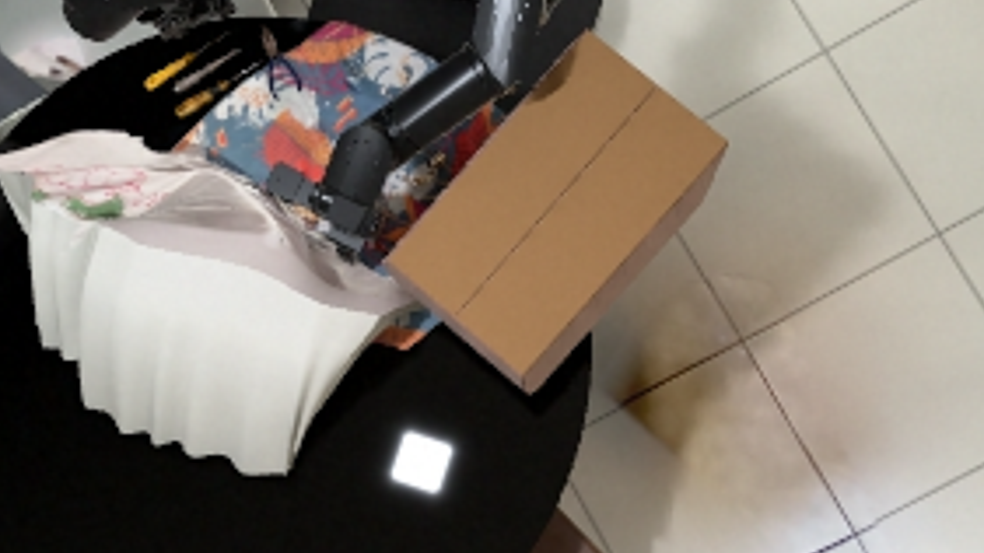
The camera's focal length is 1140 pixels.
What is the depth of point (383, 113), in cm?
145.7
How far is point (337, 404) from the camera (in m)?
1.802
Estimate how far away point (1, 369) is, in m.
1.889
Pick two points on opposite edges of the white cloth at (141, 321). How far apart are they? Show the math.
Real size ≈ 44.9 cm
Endpoints: (84, 403), (244, 178)
Apparent size = √((244 − 84)² + (403 − 178)²) = 276 px
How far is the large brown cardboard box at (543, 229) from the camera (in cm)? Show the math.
Real size ≈ 40.9 cm
Endpoints: (454, 332), (664, 91)
Apparent size = √((664 − 454)² + (332 − 91)²) = 320 px
Depth = focal length × real size / apparent size = 1140 × 40.9 / 320 = 145.7 cm
